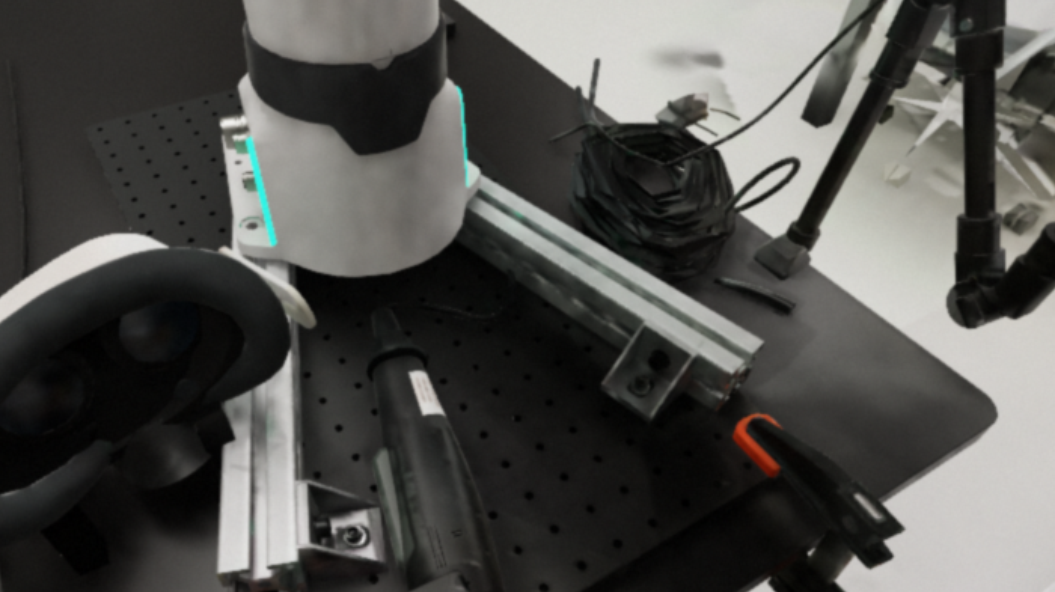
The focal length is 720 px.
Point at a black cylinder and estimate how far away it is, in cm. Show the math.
Location: (458, 555)
Edge pixels: (382, 513), (477, 489)
Size in pixels = sqrt((477 - 382)**2 + (513 - 489)**2) = 98 px
Real size ~ 5.2 cm
Depth = focal length * real size / size in pixels = 720 * 5.2 / 98 = 38.2 cm
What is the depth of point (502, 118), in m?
0.729
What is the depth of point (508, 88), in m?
0.770
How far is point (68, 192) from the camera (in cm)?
63.5
